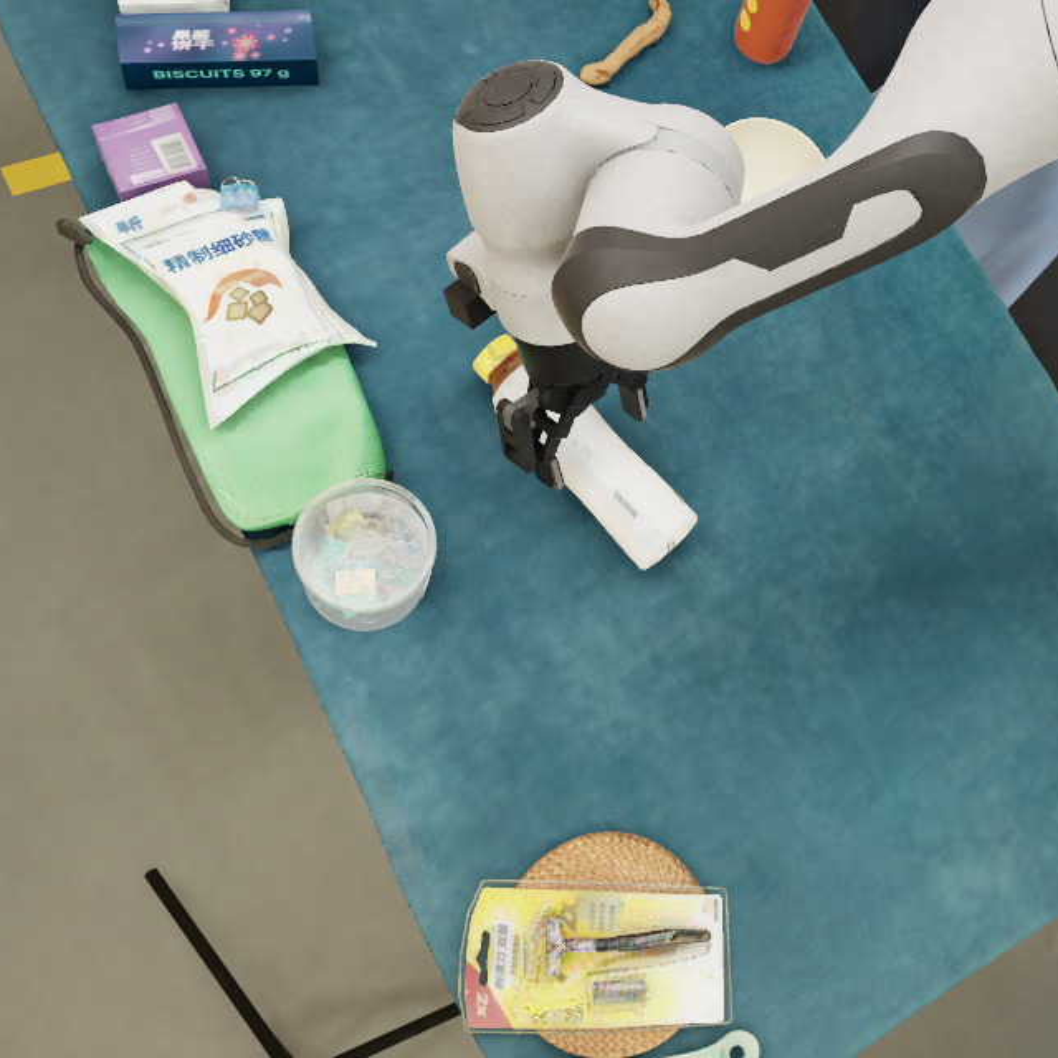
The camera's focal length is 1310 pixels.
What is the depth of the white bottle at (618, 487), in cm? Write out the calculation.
True size ~ 5.9 cm
Edge pixels: (592, 513), (644, 462)
Size in the image = sqrt((644 - 592)**2 + (513 - 462)**2) = 73 px
Depth = focal length * true size / size in the image = 1310 * 5.9 / 73 = 105.9 cm
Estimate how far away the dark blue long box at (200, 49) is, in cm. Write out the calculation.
True size ~ 16.1 cm
Edge pixels: (117, 52), (315, 47)
Size in the image = sqrt((315 - 117)**2 + (52 - 47)**2) = 198 px
Depth = focal length * true size / size in the image = 1310 * 16.1 / 198 = 106.5 cm
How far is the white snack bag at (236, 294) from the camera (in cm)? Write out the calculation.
True size ~ 18.5 cm
Edge pixels: (167, 185), (284, 371)
Size in the image = sqrt((284 - 167)**2 + (371 - 185)**2) = 220 px
Depth = focal length * true size / size in the image = 1310 * 18.5 / 220 = 110.2 cm
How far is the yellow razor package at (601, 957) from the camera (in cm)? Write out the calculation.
True size ~ 20.2 cm
Edge pixels: (459, 957), (730, 957)
Size in the image = 730 - 459 = 271 px
Depth = focal length * true size / size in the image = 1310 * 20.2 / 271 = 97.6 cm
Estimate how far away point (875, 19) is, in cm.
146.4
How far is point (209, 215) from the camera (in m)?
1.06
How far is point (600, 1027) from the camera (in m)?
0.96
